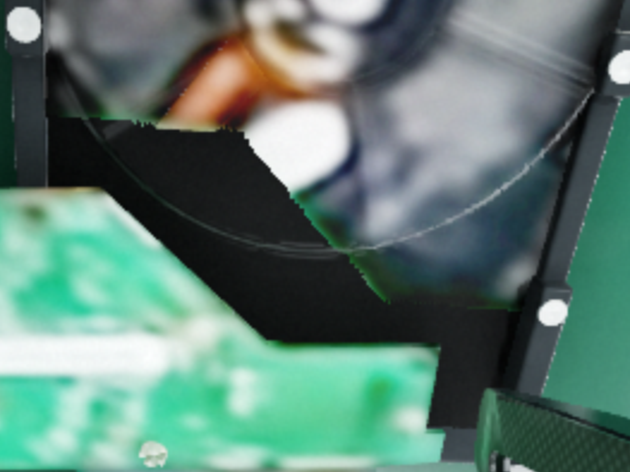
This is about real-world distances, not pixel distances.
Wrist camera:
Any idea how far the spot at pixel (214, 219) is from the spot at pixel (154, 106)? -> 0.022 m.
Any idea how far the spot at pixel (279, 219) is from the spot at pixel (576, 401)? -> 0.096 m.
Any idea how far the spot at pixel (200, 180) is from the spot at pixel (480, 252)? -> 0.054 m.
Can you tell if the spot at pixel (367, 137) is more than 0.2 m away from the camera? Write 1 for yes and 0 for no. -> 0
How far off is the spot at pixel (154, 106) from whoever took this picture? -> 0.128 m.
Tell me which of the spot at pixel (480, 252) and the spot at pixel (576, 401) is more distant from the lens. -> The spot at pixel (576, 401).
